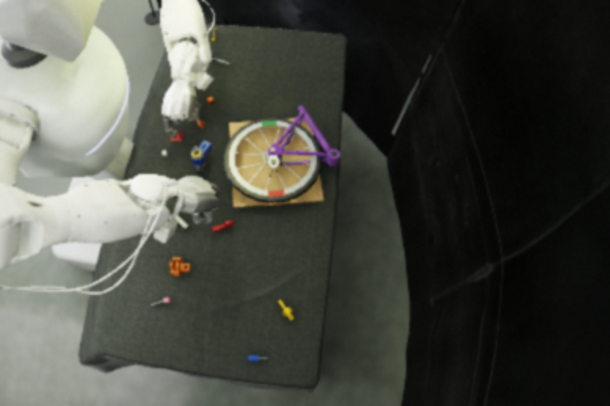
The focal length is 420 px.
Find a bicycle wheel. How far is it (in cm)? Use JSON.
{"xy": [273, 152], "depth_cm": 113.5}
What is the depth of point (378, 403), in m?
1.659
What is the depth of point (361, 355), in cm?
173.7
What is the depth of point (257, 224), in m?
1.154
